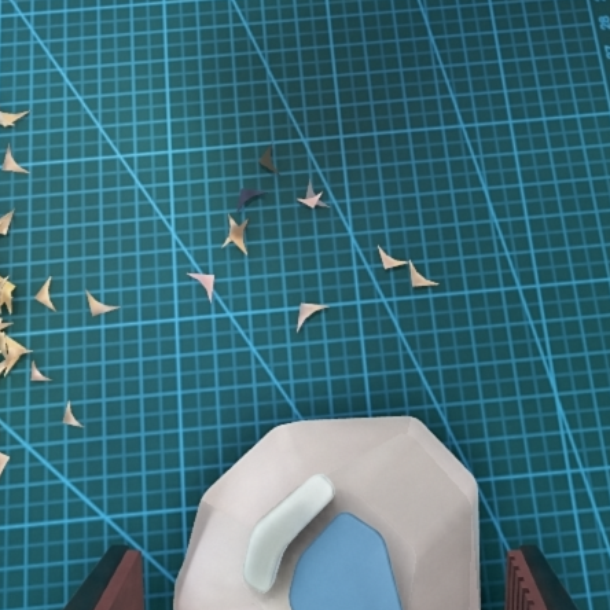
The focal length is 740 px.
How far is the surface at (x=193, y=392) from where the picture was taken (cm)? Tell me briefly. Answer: Along the camera's viewing axis, the surface at (x=193, y=392) is 20.4 cm out.
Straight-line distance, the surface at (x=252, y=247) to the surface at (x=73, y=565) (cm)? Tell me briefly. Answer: The Euclidean distance from the surface at (x=252, y=247) to the surface at (x=73, y=565) measures 9.5 cm.
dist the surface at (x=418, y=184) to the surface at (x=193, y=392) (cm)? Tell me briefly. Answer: Measured point to point, the surface at (x=418, y=184) and the surface at (x=193, y=392) are 8.6 cm apart.
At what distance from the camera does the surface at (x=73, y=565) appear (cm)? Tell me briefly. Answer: The range from the camera to the surface at (x=73, y=565) is 19.6 cm.
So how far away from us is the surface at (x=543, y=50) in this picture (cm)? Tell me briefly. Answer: In camera coordinates, the surface at (x=543, y=50) has a depth of 22.1 cm.
